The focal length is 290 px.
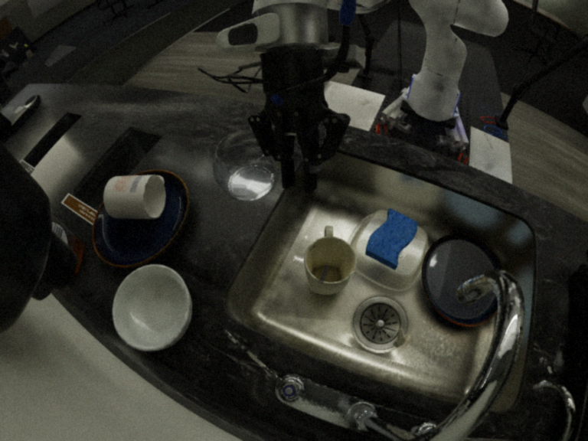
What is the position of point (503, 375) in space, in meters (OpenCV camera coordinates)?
(0.103, 0.076, 0.101)

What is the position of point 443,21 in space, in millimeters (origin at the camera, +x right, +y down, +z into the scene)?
(351, -468, 500)

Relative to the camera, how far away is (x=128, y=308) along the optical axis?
15.82 inches

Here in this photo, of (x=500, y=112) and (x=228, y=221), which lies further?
(x=500, y=112)

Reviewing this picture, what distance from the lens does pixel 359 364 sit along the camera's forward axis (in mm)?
491

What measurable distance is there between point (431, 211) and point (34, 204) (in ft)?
2.251

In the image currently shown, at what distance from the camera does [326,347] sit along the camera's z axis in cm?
51.7

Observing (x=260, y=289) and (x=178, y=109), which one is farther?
(x=178, y=109)

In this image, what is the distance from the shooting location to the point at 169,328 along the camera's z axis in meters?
0.402

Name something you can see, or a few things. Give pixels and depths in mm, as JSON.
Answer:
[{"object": "cream mug", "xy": [326, 249], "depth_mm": 560}, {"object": "faucet handle", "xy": [289, 390], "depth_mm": 300}, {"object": "spout", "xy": [463, 415], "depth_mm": 103}, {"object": "blue sponge", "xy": [387, 243], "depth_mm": 547}, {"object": "white bowl", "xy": [147, 306], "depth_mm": 420}, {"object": "white mug", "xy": [119, 192], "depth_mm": 447}]

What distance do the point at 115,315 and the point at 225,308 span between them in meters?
0.178

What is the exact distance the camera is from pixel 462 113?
2.700 feet

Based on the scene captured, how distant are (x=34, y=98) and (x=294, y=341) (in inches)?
59.24

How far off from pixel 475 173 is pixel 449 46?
1.049 ft

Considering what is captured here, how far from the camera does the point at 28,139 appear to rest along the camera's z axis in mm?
760

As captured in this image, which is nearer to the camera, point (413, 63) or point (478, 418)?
point (478, 418)

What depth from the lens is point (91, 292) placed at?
0.442 meters

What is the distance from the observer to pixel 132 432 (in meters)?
0.135
